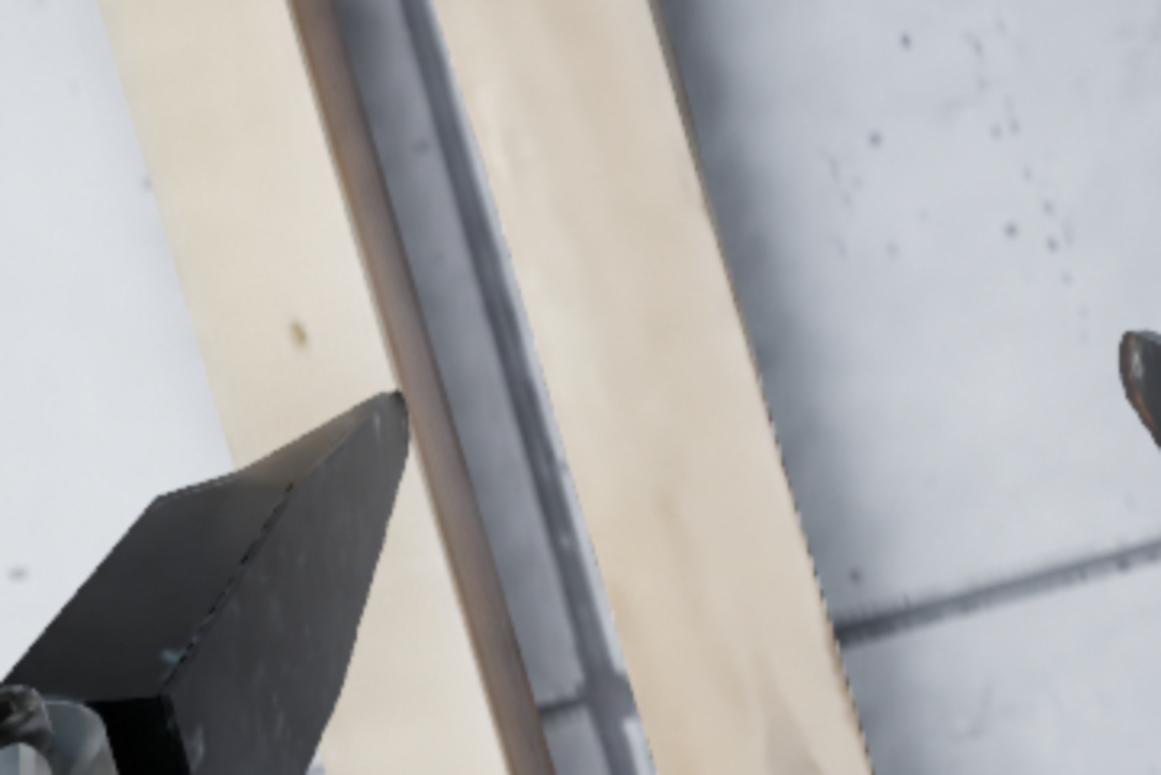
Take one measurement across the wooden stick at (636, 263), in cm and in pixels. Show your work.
Actual size ≈ 3.2 cm
Edge pixels: (521, 297), (723, 239)
Size in the image = √((723 - 521)² + (297 - 239)²) = 210 px
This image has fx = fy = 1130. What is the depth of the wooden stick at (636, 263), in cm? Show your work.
Depth = focal length · actual size / size in the image = 1130 · 3.2 / 210 = 17.2 cm
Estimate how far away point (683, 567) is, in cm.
17.2
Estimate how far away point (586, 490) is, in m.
0.172
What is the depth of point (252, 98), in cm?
17.0
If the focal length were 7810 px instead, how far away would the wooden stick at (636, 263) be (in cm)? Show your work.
Depth = focal length · actual size / size in the image = 7810 · 3.2 / 210 = 119.0 cm
